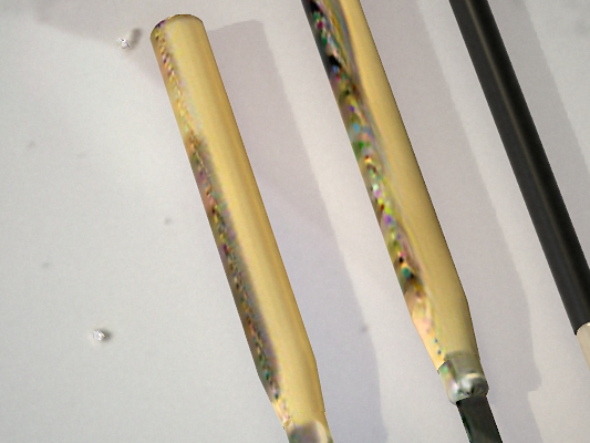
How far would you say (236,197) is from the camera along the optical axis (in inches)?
22.36

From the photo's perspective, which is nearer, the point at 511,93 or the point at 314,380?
the point at 314,380

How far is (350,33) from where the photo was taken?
58.9 centimetres

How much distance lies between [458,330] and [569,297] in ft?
0.089

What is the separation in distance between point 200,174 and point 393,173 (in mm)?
42

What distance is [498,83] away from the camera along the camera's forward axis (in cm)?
58.9

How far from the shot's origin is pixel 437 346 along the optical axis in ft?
1.822

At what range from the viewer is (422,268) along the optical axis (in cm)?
56.1

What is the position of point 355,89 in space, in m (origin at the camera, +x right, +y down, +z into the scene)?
(0.013, -0.029, 0.583)

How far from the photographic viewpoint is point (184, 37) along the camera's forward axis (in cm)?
58.7

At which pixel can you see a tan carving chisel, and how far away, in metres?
(383, 156), 0.574 metres

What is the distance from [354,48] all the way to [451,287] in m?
0.062

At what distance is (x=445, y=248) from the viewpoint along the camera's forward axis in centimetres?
56.6

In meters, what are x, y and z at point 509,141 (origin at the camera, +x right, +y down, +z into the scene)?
(0.047, -0.018, 0.584)

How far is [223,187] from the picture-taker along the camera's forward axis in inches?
22.42

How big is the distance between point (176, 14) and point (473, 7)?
67 millimetres
